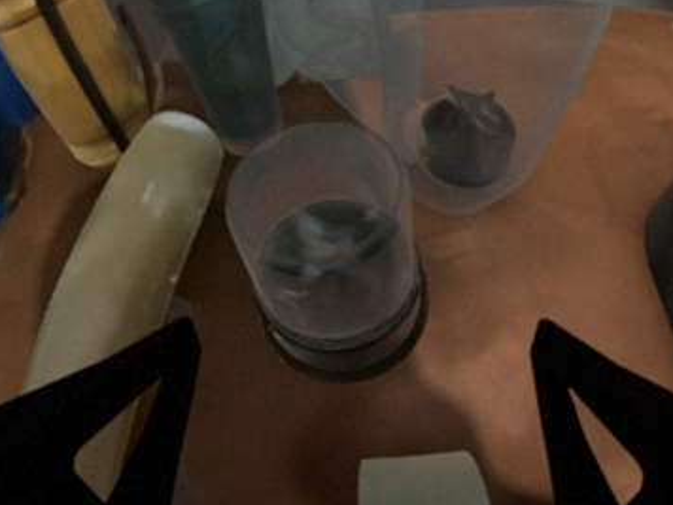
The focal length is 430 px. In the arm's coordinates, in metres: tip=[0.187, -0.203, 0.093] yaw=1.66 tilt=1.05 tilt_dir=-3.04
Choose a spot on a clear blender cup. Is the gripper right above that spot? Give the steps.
Clear blender cup: at (354, 265)
Going straight down, the gripper lands at: (374, 399)
Error right in the picture: about -0.003 m
Error up in the picture: about 0.028 m
Picture right, in the arm's axes = (cos(yaw), sin(yaw)) = (cos(1.66), sin(1.66)) = (-0.089, 0.996)
Picture up, in the arm's axes = (-sin(yaw), cos(yaw)) = (-0.996, -0.089)
Move = error right * picture right + error up * picture up = -0.003 * (-0.089, 0.996) + 0.028 * (-0.996, -0.089) = (-0.028, -0.005) m
Goal = tip + move = (0.187, -0.203) + (-0.028, -0.005) = (0.159, -0.208) m
Distance to move = sqrt((-0.028)^2 + (-0.005)^2) = 0.028 m
Lined up (within 0.02 m)? 0.028 >= 0.02, so no
